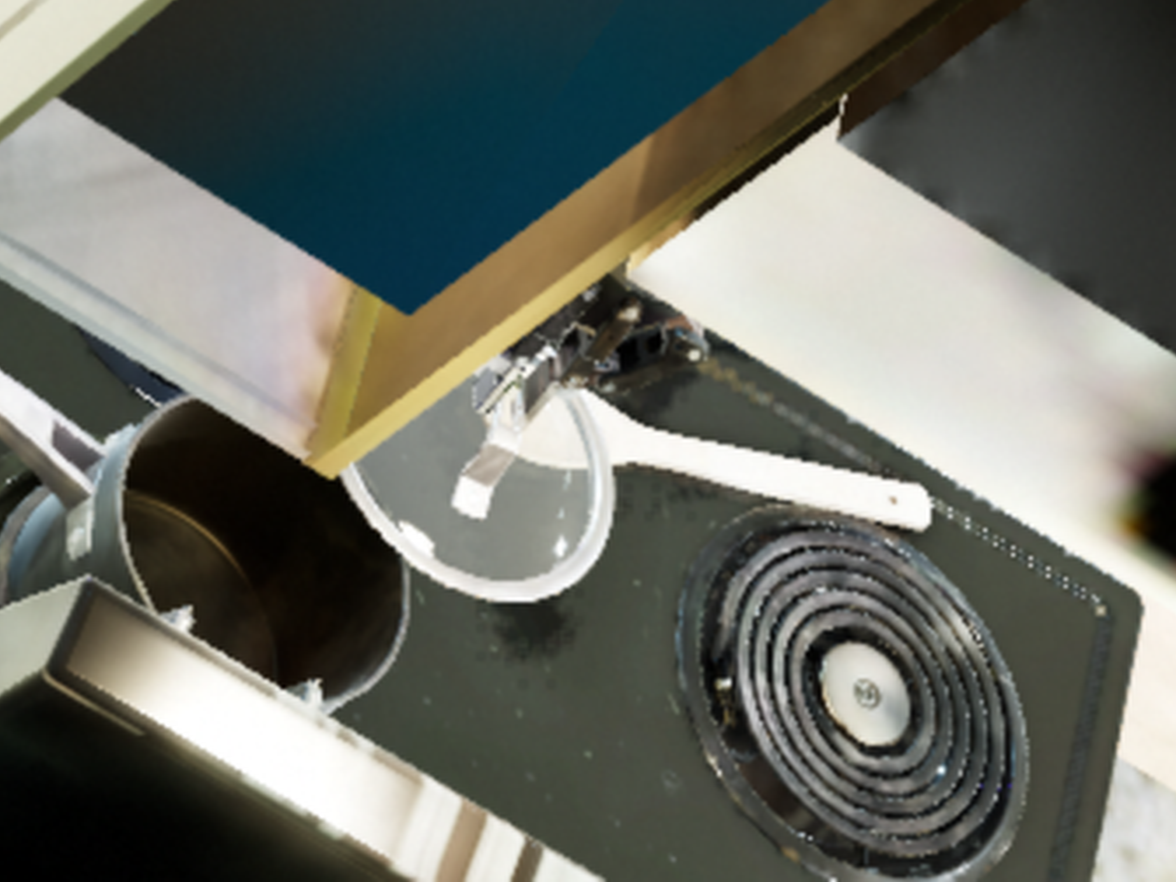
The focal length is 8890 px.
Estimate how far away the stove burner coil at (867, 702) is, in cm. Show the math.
Physical size ≈ 19.7 cm
Edges: (721, 574), (990, 810)
Size in pixels = √((990 - 721)² + (810 - 574)²) = 358 px
Distance from the camera = focal length × physical size / size in pixels = 8890 × 19.7 / 358 = 489.2 cm
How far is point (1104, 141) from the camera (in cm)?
364.8
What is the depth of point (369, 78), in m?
3.753
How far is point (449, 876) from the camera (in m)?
4.217
